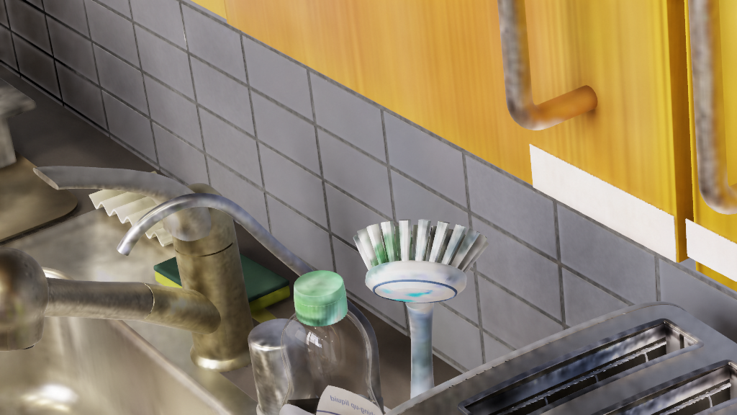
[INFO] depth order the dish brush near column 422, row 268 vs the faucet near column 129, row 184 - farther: The faucet.
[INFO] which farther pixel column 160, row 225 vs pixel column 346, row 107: Pixel column 160, row 225.
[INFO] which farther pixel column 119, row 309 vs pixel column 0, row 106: Pixel column 0, row 106.
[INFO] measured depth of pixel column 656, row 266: 124 centimeters.
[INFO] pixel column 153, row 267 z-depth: 166 centimeters.
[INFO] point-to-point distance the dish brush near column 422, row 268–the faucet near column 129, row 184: 33 centimeters.
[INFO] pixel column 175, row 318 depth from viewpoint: 148 centimeters.
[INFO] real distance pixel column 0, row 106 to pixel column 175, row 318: 48 centimeters.
